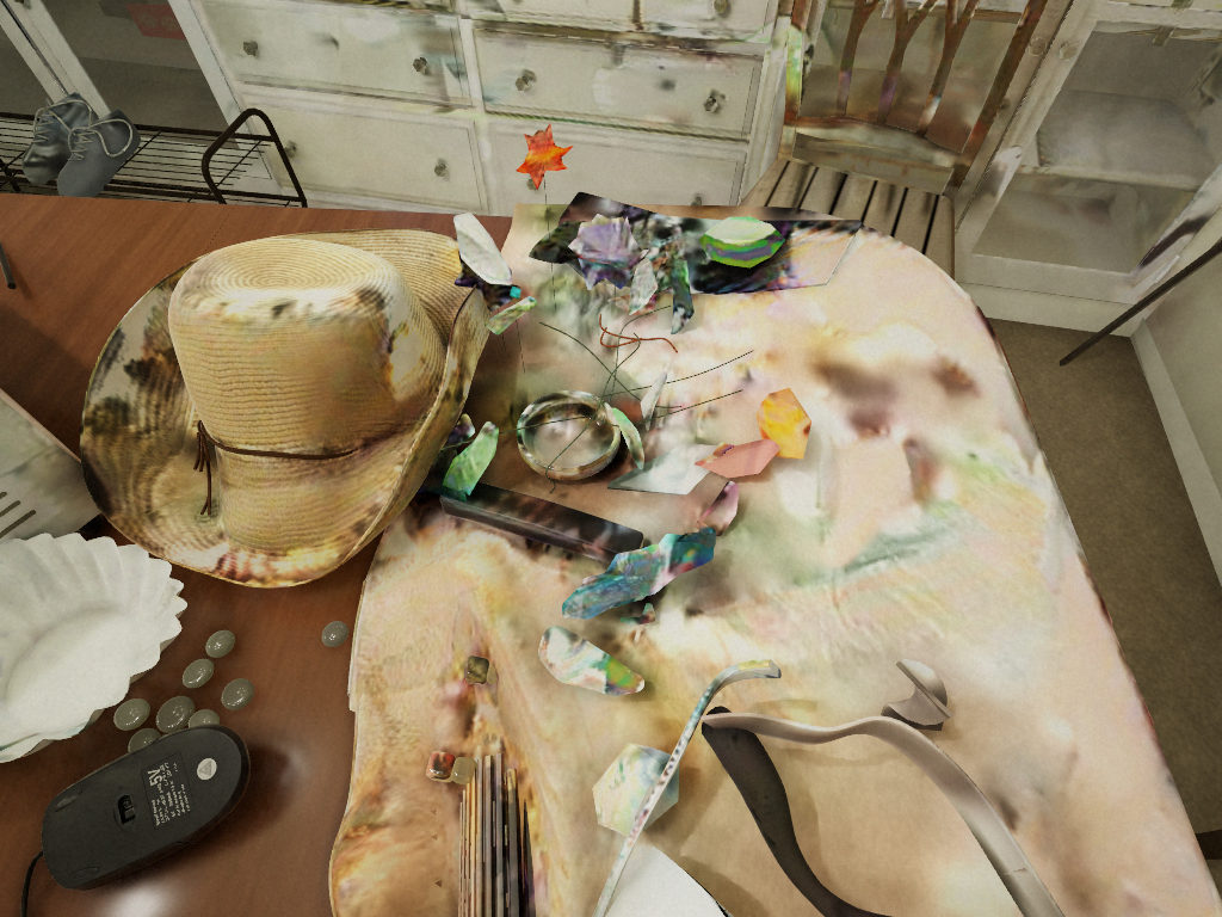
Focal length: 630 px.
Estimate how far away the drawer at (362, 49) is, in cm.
159.5
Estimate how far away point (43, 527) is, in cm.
41.4
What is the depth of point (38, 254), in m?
0.643
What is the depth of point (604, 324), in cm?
58.6
